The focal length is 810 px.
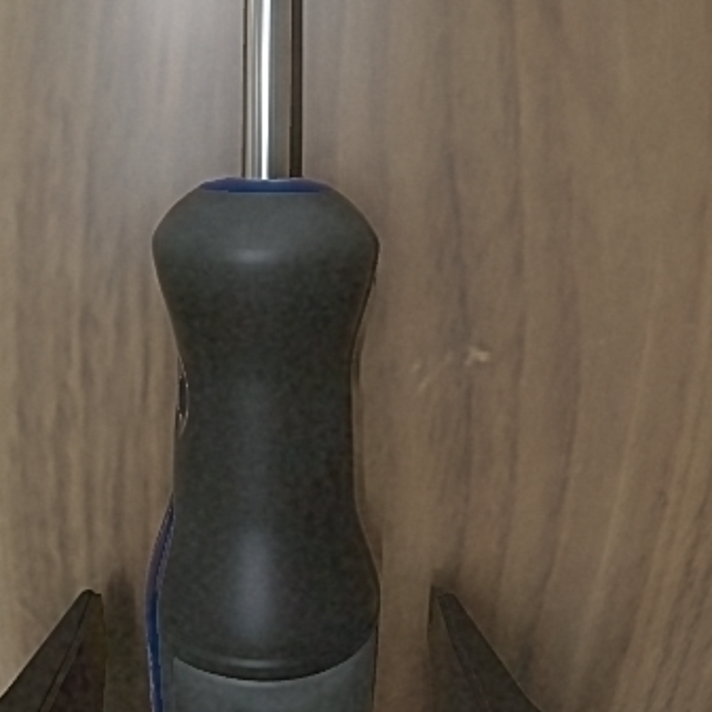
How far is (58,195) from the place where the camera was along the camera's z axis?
0.361ft

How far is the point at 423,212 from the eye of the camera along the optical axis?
0.376 feet

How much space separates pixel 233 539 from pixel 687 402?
77 mm

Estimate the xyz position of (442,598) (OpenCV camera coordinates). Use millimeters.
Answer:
(13, 37, 119)

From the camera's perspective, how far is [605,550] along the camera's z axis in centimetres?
13.5

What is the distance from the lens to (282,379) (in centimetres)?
9.3

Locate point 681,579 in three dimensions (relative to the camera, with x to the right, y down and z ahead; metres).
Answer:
(0.060, 0.043, 0.139)

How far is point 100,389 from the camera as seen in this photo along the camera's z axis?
0.120 meters

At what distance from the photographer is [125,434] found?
12.2 centimetres

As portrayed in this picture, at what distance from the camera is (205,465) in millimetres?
97

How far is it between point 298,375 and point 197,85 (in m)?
0.045

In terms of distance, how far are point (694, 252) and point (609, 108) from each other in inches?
1.07

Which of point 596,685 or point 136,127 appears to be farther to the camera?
point 596,685

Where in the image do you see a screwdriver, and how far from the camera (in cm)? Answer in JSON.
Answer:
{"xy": [256, 558], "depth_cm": 9.7}

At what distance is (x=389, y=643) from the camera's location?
13.8 centimetres

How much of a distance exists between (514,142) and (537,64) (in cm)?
1.2

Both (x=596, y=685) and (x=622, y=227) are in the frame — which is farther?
(x=596, y=685)
